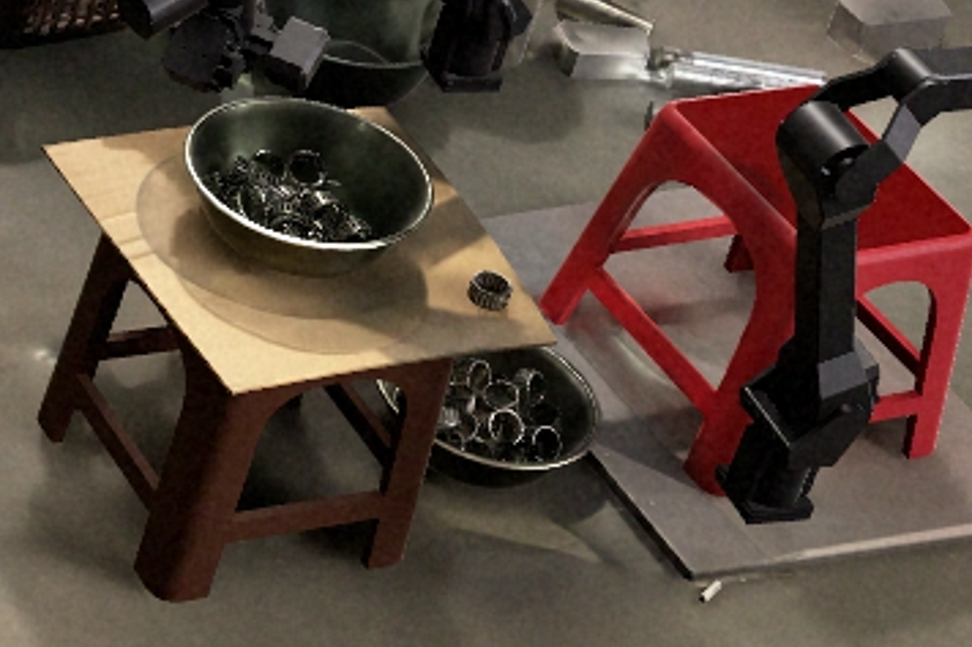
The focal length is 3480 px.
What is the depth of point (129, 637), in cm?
286.3
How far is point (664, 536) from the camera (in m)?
3.126
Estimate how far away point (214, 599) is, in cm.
292.8
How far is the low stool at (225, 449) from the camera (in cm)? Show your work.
True span ≈ 33.9 cm
Endpoints: (47, 386), (414, 517)
Span in the image = √((414 − 47)² + (517 − 386)²) = 390 px
Distance from the camera = focal length × true span ÷ span in the image = 3480 × 33.9 ÷ 390 = 302.5 cm
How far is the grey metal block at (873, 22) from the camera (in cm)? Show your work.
True span ≈ 14.7 cm
Endpoints: (827, 28), (950, 14)
Span in the image = √((950 − 827)² + (28 − 14)²) = 124 px
Distance from the camera = focal length × true span ÷ span in the image = 3480 × 14.7 ÷ 124 = 412.5 cm
